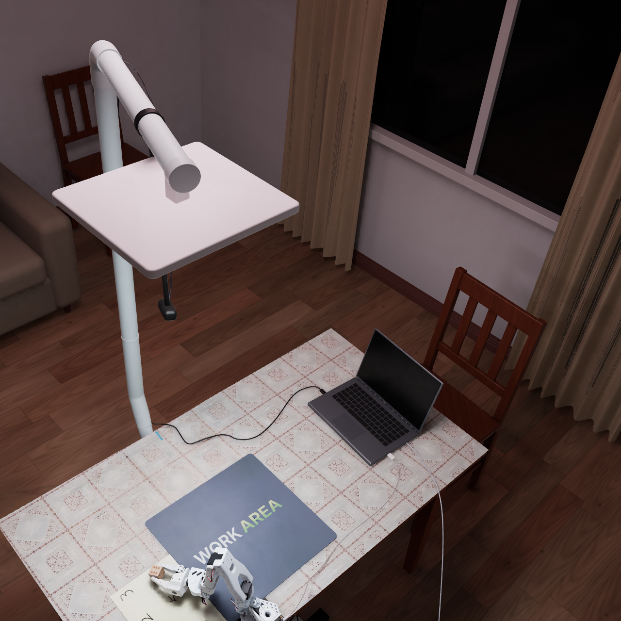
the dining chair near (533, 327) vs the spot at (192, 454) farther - The dining chair near (533, 327).
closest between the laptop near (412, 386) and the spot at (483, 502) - The laptop near (412, 386).
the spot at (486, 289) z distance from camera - 2.78 m.
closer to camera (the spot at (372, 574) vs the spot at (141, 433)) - The spot at (141, 433).
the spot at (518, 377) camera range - 2.77 m.
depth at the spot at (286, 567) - 2.01 m.
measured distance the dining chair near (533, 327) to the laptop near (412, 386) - 0.57 m.
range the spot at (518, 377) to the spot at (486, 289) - 0.35 m.
